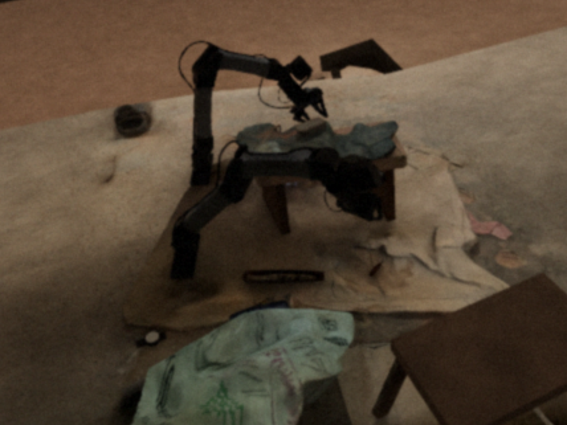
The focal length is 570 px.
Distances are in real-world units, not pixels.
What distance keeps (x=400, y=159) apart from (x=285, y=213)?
0.38 m

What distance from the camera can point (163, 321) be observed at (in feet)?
5.08

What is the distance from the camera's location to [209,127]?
6.555ft

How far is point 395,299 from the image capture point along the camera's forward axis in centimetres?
155.4

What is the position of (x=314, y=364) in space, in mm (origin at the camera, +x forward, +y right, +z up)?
(1245, 65, -324)

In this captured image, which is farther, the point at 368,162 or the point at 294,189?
the point at 294,189

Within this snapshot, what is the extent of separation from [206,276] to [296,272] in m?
0.27

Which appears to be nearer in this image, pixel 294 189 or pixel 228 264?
pixel 228 264

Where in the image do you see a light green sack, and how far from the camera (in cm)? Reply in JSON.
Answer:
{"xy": [239, 367], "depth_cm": 126.3}

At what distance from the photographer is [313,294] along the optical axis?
159.7 cm

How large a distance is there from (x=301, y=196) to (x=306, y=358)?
0.78 meters

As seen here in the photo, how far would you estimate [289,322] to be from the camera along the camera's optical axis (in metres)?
1.39

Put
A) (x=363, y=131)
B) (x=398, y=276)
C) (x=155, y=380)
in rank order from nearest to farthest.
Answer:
(x=155, y=380), (x=398, y=276), (x=363, y=131)

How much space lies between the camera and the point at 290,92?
79.41 inches

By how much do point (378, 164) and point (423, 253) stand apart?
28.3cm

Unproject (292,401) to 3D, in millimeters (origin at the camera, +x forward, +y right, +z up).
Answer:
(1172, 16, -380)

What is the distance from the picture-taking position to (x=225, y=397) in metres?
1.24

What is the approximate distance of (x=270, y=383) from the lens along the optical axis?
1.21m

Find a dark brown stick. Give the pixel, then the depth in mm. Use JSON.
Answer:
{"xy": [280, 277], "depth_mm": 1614}
